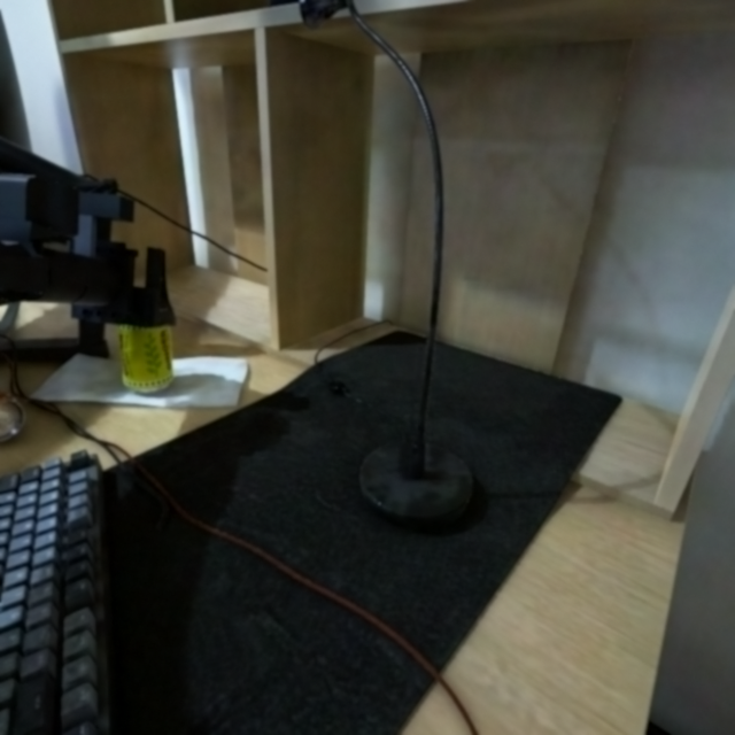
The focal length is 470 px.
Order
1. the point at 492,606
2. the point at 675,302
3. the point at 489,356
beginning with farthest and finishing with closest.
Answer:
the point at 489,356, the point at 675,302, the point at 492,606

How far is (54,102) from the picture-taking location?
5.135 feet

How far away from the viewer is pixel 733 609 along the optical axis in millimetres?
752

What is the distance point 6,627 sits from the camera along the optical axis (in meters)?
0.326

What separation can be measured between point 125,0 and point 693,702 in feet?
5.776

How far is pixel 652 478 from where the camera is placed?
1.756 ft

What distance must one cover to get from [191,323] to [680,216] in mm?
841

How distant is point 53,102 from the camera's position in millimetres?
1570

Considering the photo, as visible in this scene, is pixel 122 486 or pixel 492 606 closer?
pixel 492 606

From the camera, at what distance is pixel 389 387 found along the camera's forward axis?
27.14 inches

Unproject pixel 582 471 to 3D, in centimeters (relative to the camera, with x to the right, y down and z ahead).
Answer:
(25.0, 12.1, 54.1)

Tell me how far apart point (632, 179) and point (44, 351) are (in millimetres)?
924

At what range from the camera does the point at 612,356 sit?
29.14 inches

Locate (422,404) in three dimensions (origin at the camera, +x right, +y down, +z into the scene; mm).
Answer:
(54, 37, 461)

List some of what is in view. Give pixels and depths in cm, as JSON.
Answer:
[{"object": "reddish-brown cable", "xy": [466, 716], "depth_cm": 31.5}, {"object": "white paper", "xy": [68, 385], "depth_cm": 69.2}, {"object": "desk lamp", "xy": [410, 481], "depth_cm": 49.1}, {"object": "black desk mat", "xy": [289, 448], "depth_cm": 57.3}]

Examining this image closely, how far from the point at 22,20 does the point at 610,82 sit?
1.874 meters

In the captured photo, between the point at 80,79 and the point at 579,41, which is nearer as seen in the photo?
the point at 579,41

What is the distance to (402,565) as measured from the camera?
0.424 m
